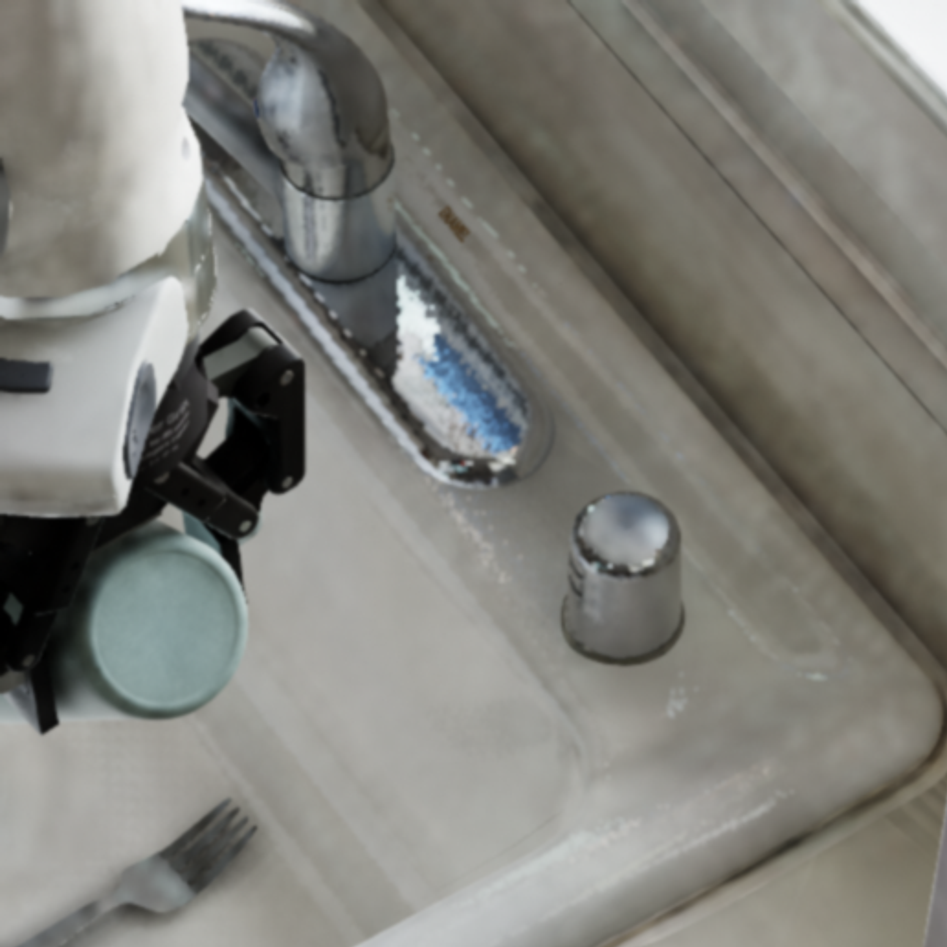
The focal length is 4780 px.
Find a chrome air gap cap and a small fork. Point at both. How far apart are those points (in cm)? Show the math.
Chrome air gap cap: at (639, 566), depth: about 173.5 cm
Small fork: at (160, 883), depth: about 193.7 cm
Difference across the image: about 23.1 cm
Depth difference = 193.7 - 173.5 = 20.2 cm
Total distance = sqrt(difference across the image^2 + depth difference^2) = sqrt(23.1^2 + 20.2^2) = 30.7 cm
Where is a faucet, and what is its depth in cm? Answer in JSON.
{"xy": [314, 100], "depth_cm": 178.3}
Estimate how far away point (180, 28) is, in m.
1.274
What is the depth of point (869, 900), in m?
1.728
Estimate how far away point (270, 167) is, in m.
1.852
